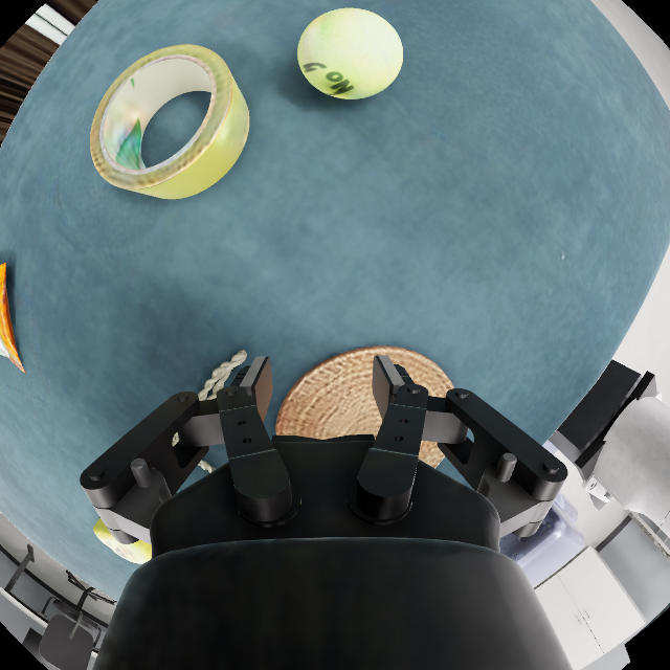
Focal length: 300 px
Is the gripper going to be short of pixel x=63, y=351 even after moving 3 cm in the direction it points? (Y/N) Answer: Y.
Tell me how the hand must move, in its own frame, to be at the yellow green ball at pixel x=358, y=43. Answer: Right by 2 cm, up by 18 cm and forward by 1 cm.
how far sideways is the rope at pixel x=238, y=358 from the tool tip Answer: Left by 6 cm.
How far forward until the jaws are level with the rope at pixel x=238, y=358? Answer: Around 6 cm.
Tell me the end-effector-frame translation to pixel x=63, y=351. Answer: Left by 25 cm, down by 1 cm and forward by 6 cm.
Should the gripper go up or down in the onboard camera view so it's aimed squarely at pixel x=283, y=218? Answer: Up.
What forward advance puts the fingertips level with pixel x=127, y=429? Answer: Around 6 cm.
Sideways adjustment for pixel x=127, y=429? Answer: Left by 19 cm.
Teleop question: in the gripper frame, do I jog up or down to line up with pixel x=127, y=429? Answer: Down.
